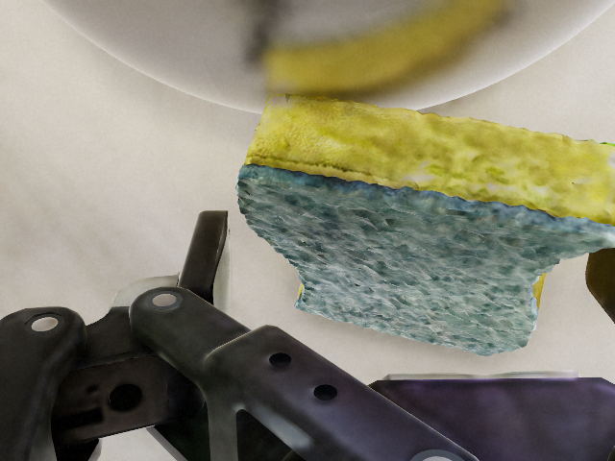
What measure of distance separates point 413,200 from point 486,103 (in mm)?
108

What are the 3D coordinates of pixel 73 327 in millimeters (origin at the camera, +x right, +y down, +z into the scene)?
(-37, 15, 106)

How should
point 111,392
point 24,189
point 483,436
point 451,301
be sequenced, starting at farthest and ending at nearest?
point 24,189 → point 451,301 → point 111,392 → point 483,436

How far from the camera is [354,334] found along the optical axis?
245 mm

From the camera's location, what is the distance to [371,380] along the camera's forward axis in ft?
0.813

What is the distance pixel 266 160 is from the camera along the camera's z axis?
0.430 feet

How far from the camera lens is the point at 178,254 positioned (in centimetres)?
25.1

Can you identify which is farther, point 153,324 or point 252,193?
point 252,193

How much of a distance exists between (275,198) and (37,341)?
0.054 m

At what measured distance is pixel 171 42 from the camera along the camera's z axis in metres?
0.127

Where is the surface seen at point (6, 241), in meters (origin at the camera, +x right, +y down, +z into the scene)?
(-0.101, 0.004, 0.226)

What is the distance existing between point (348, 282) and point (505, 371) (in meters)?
0.084

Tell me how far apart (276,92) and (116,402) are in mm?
67

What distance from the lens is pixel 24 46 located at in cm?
24.9

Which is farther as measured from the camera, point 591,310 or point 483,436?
point 591,310

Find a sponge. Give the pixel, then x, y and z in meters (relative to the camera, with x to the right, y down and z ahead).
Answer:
[371,256], at (0.015, 0.006, 0.159)

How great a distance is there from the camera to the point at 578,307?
22.7 centimetres

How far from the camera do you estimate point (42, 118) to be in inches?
9.88
